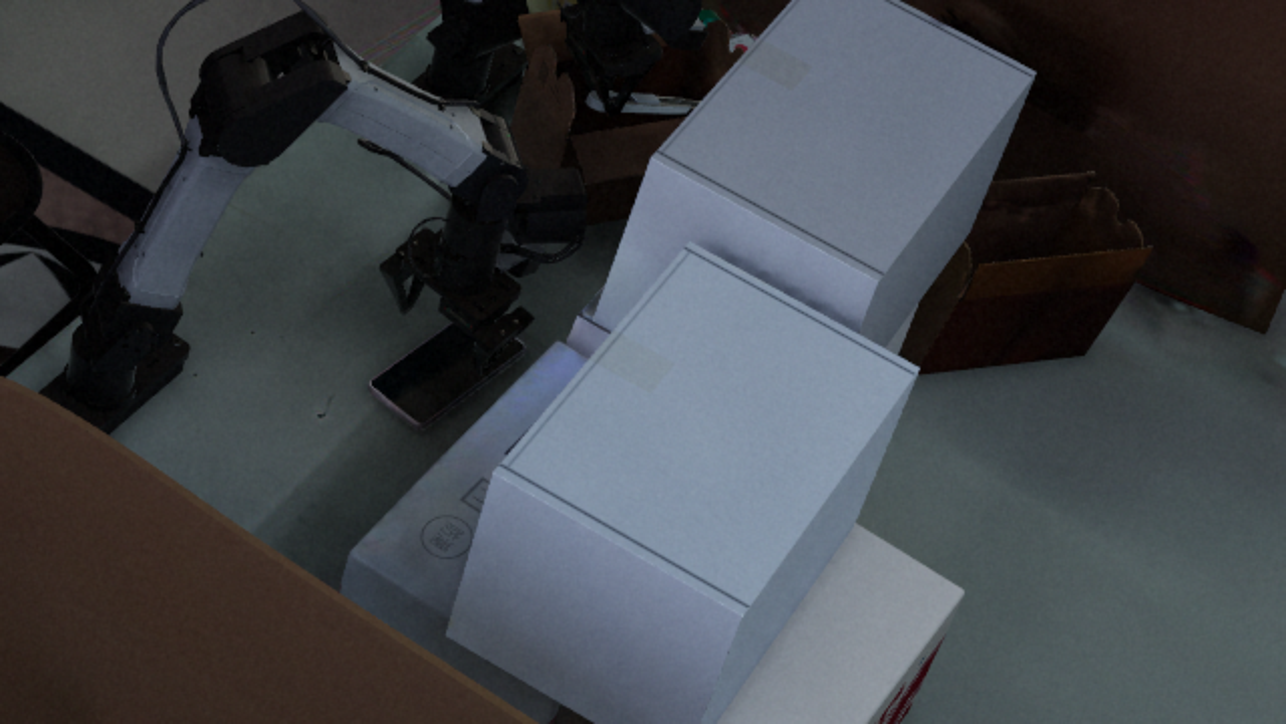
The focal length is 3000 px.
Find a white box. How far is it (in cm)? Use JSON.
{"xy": [627, 552], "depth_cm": 235.2}
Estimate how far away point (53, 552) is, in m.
2.22
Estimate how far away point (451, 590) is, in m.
2.56
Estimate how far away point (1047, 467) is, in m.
3.08
